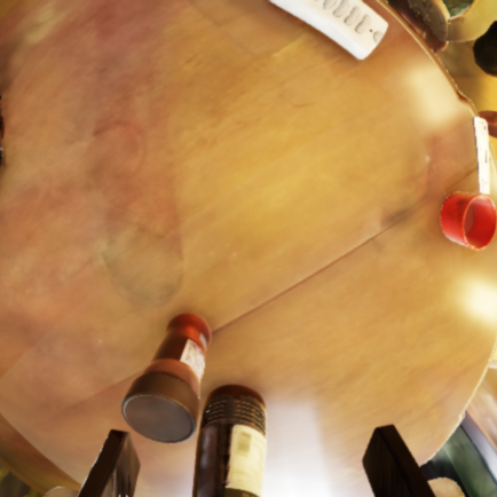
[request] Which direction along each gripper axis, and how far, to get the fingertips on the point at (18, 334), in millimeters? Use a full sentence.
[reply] The gripper should go 291 millimetres to the left, 70 millimetres down and 174 millimetres forward.
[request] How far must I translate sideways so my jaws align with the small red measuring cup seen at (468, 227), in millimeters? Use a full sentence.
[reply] Seen from the wrist camera, the small red measuring cup seen at (468, 227) is offset from the fingertips by 228 millimetres to the right.
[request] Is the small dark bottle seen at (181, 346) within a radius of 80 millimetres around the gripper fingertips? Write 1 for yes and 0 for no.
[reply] 0
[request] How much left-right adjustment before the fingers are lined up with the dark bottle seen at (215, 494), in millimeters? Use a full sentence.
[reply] The lateral offset of the dark bottle seen at (215, 494) from the gripper fingertips is 23 millimetres to the left.
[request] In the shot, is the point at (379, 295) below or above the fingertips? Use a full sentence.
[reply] In the shot, the point at (379, 295) is above the fingertips.
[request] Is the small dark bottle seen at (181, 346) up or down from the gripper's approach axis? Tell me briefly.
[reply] The gripper should go down.
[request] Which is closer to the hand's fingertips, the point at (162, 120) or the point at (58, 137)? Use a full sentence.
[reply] Weighing the point at (162, 120) against the point at (58, 137), the one closer to the hand is the point at (162, 120).
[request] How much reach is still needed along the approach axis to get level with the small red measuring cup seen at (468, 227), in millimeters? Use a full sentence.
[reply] Along the gripper's pointing direction, the small red measuring cup seen at (468, 227) lies ahead of the fingertips by 146 millimetres.
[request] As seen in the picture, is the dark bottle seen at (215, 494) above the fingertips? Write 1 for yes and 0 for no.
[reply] 0.
